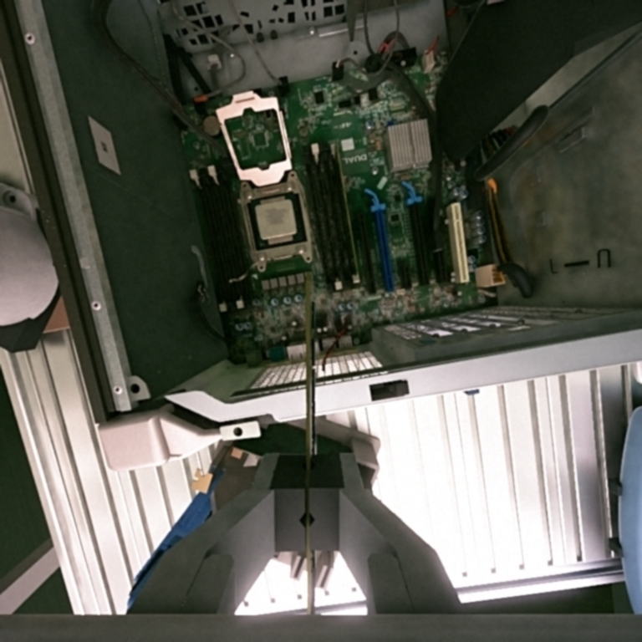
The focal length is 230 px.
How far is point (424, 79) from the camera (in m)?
0.249
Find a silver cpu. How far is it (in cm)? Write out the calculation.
Position in the image: (277, 216)
Edges: (271, 197), (280, 242)
Apparent size = √((280 - 271)² + (242 - 197)²) = 46 px
Actual size ≈ 5.0 cm
Distance from the camera = focal length · actual size / apparent size = 230 · 5.0 / 46 = 25.0 cm
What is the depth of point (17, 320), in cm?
27.1
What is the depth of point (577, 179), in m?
0.172
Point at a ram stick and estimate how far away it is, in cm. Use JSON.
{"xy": [308, 344], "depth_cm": 6.5}
